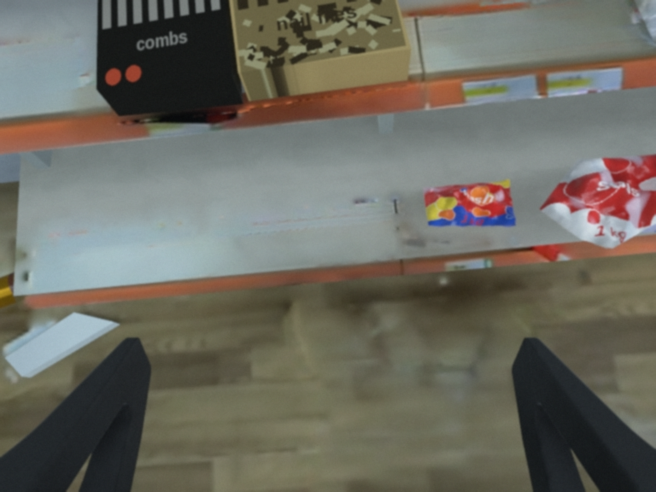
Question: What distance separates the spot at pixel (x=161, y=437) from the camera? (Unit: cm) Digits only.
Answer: 105.7

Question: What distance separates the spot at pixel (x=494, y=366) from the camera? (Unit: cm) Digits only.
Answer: 105.4

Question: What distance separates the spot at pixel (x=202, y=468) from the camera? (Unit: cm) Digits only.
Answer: 103.3

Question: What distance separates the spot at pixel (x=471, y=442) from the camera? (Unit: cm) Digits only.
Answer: 101.3

